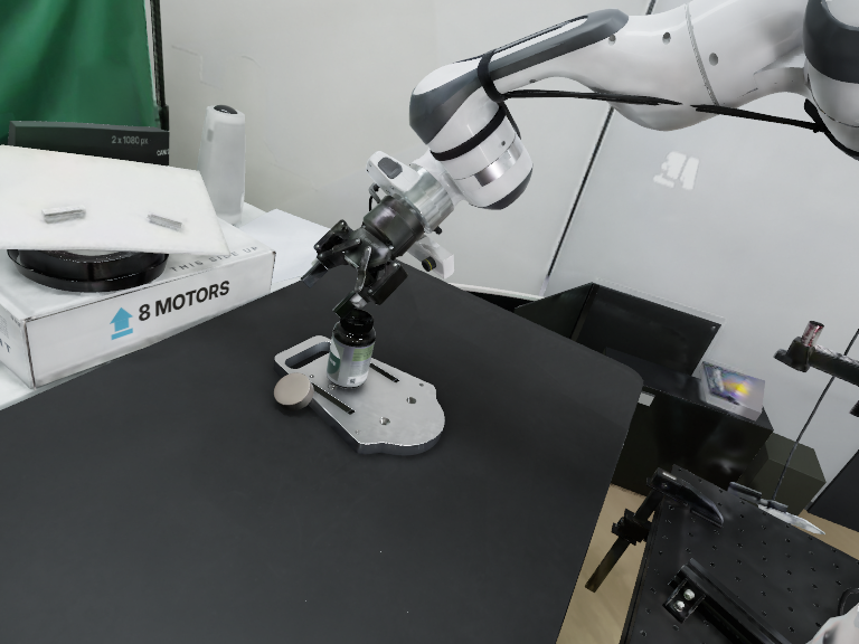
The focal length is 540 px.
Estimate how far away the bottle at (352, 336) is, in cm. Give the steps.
True size ~ 12.2 cm
Edges: (342, 387), (359, 308)
Size in pixels = sqrt((359 - 342)**2 + (387 - 308)**2) = 81 px
Distance = focal length * true size / size in pixels = 540 * 12.2 / 81 = 81.3 cm
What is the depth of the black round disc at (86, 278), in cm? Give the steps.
True size ~ 5.3 cm
Edges: (86, 292), (87, 255)
Size in pixels = sqrt((87 - 86)**2 + (292 - 255)**2) = 37 px
Distance = focal length * true size / size in pixels = 540 * 5.3 / 37 = 77.4 cm
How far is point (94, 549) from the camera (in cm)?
54.9
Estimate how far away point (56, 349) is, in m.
0.743
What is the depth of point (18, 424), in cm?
65.6
